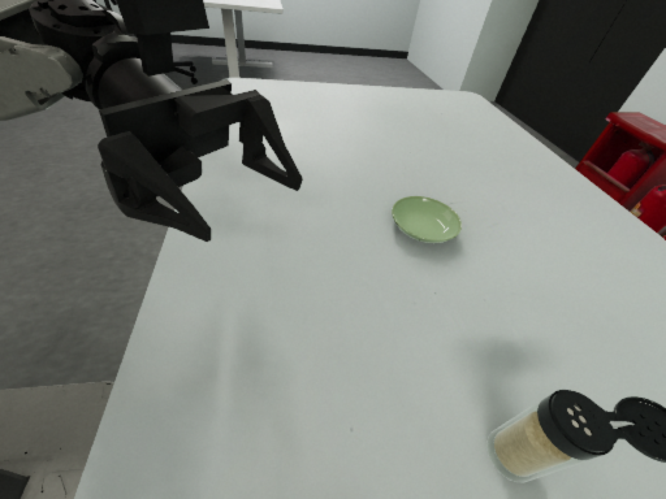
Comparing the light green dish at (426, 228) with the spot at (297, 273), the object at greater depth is the light green dish at (426, 228).
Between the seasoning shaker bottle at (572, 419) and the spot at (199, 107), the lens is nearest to the seasoning shaker bottle at (572, 419).
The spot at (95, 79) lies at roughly 24 centimeters from the camera.
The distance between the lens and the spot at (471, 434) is 27 centimeters.
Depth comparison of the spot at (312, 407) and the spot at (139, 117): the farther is the spot at (312, 407).
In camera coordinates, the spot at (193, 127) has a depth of 23 centimeters.
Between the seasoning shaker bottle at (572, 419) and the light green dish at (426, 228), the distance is 30 centimeters.
